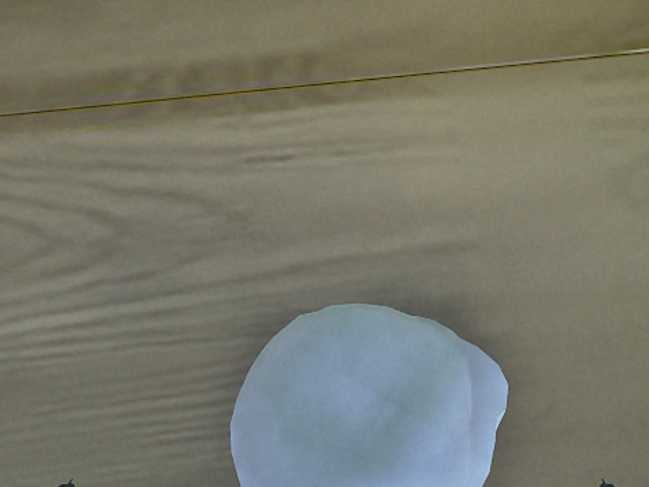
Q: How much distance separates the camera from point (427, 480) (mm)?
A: 193 mm
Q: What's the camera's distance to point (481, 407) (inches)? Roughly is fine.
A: 9 in
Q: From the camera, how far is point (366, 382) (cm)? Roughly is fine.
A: 20 cm
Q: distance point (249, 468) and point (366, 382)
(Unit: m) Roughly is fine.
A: 0.04 m
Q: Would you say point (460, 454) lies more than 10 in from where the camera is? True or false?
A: false
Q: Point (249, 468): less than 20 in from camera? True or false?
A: true
